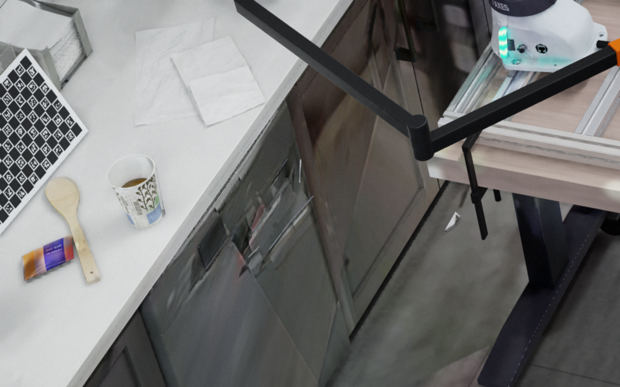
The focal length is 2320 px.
Q: Estimate the distance between the camera and the white paper napkin near (x=209, y=97). Measure in meters.
A: 4.38
Q: Depth reading at the napkin holder near (x=44, y=59) (meters)?
A: 4.43
Q: Straight-line distance, the napkin holder near (x=44, y=59) to the white paper napkin near (x=209, y=97) (meters)?
A: 0.33
